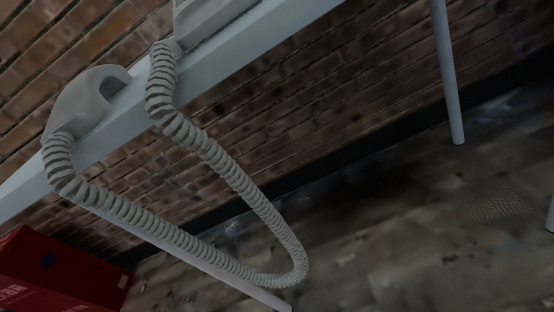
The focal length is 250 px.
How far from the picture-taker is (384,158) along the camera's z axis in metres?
0.98

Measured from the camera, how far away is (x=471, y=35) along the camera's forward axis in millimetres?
768

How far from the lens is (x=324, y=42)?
0.75m

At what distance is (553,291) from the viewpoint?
0.53m

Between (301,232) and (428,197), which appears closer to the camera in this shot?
(428,197)

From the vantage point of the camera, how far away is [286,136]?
37.51 inches

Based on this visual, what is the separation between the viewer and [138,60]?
2.434 ft

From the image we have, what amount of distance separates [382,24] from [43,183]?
83.8cm

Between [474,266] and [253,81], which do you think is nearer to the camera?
[474,266]

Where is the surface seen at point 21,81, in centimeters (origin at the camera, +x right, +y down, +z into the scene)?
(-78.3, -22.7, 75.5)

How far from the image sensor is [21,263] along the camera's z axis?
0.96 m

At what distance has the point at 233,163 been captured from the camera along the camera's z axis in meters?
0.19

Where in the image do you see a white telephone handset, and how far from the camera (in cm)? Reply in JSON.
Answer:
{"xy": [85, 89], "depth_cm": 23.4}

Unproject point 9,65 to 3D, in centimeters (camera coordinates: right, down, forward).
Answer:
(-79.8, -26.9, 73.5)

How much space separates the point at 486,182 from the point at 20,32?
1.39 metres

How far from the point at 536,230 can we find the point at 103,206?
0.88 meters

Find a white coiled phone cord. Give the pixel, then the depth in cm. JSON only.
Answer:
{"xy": [60, 157], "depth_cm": 17.6}

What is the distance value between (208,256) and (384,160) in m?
0.88

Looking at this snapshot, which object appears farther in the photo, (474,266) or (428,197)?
(428,197)
